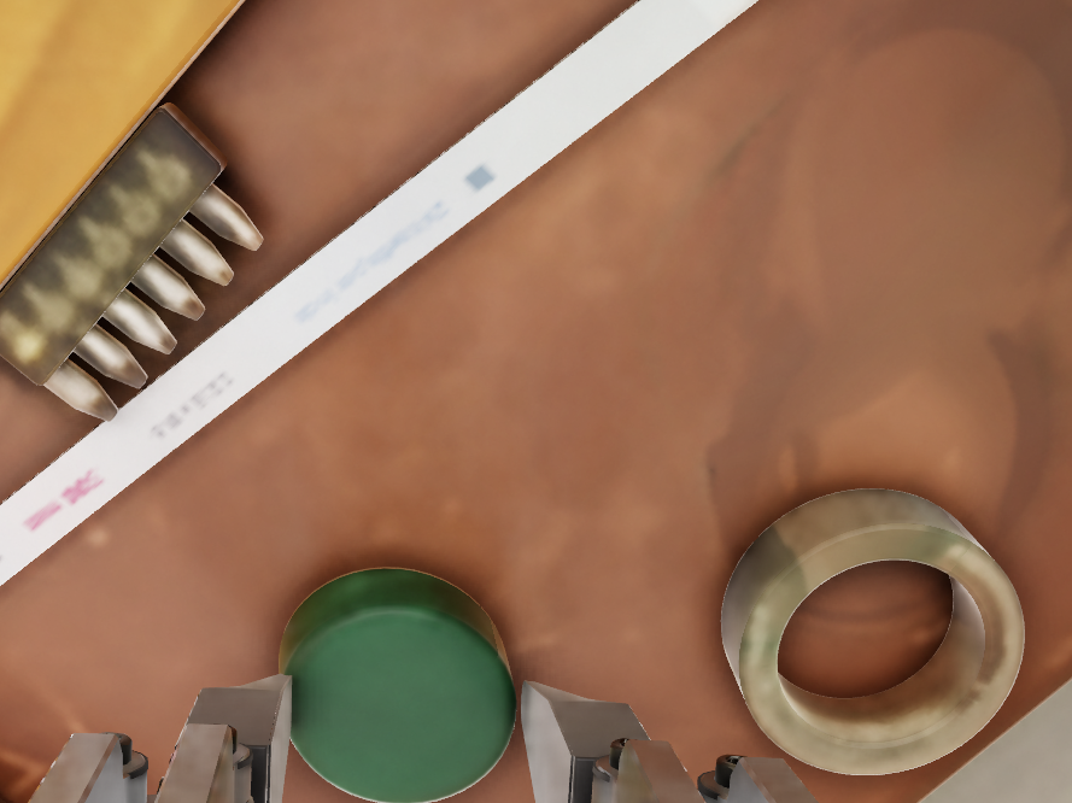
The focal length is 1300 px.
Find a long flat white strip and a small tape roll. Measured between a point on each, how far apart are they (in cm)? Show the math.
Long flat white strip: pixel (181, 390), depth ≈ 22.0 cm
Small tape roll: pixel (900, 713), depth ≈ 23.6 cm
Difference across the image ≈ 14.0 cm
Depth difference = 23.6 - 22.0 = 1.6 cm
Distance = √(difference across the image² + depth difference²) = √(14.0² + 1.6²) = 14.1 cm
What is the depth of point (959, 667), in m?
0.232
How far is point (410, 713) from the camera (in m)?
0.226
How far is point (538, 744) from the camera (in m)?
0.207
